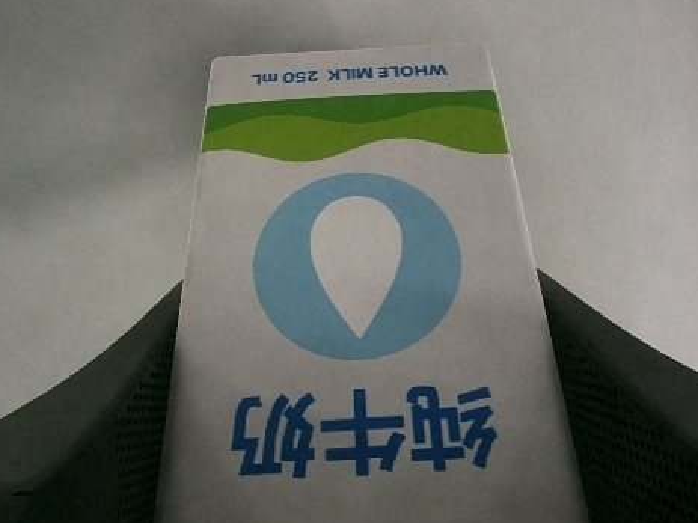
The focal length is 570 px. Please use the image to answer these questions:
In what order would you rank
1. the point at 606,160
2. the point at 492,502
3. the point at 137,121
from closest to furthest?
the point at 492,502, the point at 137,121, the point at 606,160

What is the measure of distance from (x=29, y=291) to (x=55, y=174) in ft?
0.127

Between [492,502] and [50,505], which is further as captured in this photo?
[492,502]

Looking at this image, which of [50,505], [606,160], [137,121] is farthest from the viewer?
[606,160]

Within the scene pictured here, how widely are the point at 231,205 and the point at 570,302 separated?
6.3cm

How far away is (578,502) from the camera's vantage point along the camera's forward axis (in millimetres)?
83

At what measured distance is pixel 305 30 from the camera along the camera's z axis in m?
0.167

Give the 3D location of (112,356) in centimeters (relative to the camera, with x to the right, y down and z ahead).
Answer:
(-3.8, 1.5, 8.9)

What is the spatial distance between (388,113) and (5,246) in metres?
0.119

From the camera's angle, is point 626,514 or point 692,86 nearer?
point 626,514

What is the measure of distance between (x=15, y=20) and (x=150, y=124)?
4.1 cm

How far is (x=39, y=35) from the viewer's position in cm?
14.0

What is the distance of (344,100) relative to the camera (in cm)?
11.8

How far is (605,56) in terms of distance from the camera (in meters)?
0.216

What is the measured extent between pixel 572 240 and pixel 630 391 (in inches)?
7.53

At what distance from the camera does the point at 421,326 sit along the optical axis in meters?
0.094

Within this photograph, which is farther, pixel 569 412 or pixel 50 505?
pixel 569 412

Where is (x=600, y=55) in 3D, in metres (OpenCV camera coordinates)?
(0.095, -0.078, 0.215)

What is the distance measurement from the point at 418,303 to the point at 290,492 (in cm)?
3.5

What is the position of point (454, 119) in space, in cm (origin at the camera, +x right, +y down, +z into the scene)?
(2.1, -2.9, 11.5)

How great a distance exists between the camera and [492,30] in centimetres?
19.2

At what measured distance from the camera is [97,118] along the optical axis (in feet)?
0.507

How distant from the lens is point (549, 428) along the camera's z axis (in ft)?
0.286
